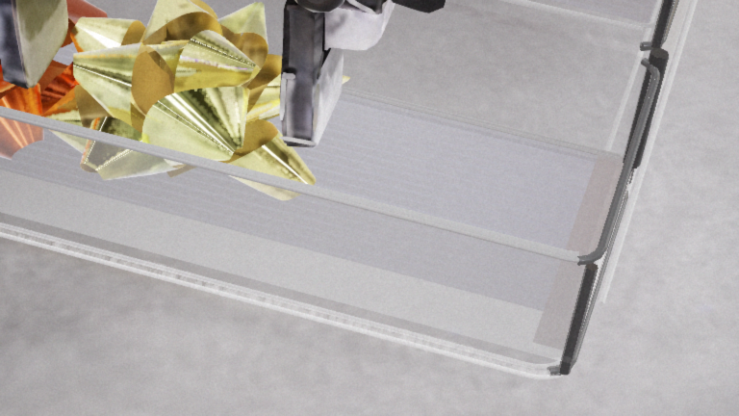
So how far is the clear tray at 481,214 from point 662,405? 6.4 centimeters
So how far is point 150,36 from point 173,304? 7.0 centimeters
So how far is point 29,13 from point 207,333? 7.7 centimeters
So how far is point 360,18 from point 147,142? 6.4 centimeters
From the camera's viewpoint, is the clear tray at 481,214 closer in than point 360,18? no
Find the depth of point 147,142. 39.0 centimeters
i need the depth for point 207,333 38.4 centimeters
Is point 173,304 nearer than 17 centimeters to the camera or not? no
